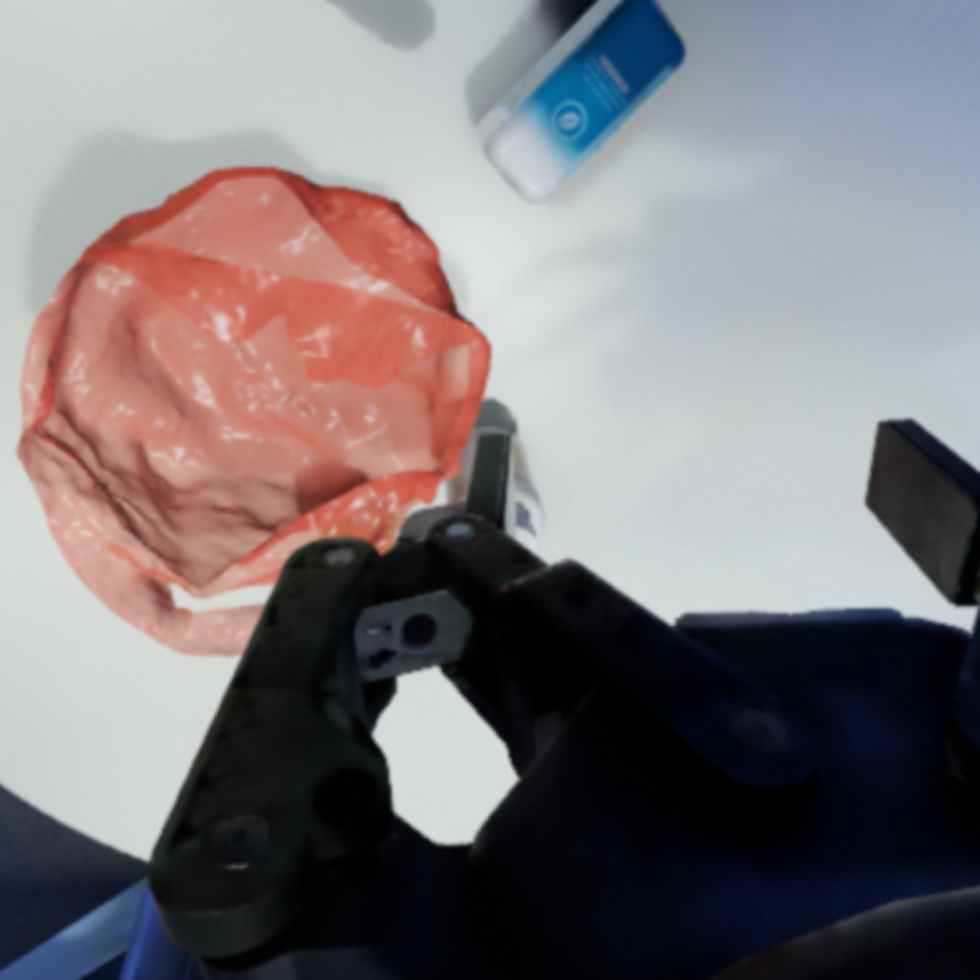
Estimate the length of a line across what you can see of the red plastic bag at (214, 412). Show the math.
True size ≈ 22.9 cm
Edge pixels: (50, 530), (438, 253)
Apparent size = √((438 - 50)² + (530 - 253)²) = 477 px
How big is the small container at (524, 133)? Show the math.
True size ≈ 9.6 cm
Edge pixels: (500, 174), (664, 10)
Apparent size = √((664 - 500)² + (174 - 10)²) = 232 px
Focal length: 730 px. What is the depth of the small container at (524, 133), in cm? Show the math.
Depth = focal length · true size / apparent size = 730 · 9.6 / 232 = 30.2 cm
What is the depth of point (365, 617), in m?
0.11
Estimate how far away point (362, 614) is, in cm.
10.9
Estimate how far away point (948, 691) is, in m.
0.08
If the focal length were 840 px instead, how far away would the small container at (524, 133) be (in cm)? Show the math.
Depth = focal length · true size / apparent size = 840 · 9.6 / 232 = 34.8 cm
